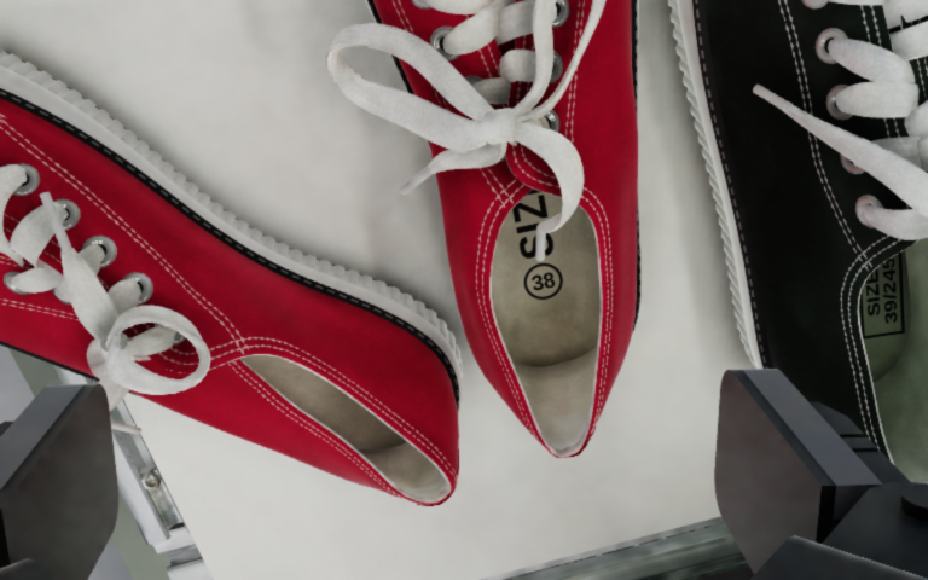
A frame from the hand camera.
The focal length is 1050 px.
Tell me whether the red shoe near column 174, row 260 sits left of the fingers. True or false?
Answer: True
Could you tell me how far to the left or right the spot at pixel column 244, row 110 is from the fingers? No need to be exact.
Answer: Left by 0.06 meters
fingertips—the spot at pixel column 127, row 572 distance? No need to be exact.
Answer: Approximately 0.42 meters
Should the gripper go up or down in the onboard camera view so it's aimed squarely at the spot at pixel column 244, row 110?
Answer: Up
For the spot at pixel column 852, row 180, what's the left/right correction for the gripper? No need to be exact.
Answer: Right by 0.13 meters
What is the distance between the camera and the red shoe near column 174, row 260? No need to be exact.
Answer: Approximately 0.32 meters
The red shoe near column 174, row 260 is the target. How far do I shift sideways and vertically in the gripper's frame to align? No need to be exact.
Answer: Left by 0.07 meters and down by 0.02 meters
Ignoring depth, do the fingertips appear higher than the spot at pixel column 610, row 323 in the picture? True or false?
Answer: False
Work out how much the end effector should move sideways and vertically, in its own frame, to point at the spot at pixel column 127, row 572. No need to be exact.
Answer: Left by 0.15 meters and down by 0.22 meters
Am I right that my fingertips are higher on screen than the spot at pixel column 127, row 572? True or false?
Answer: True
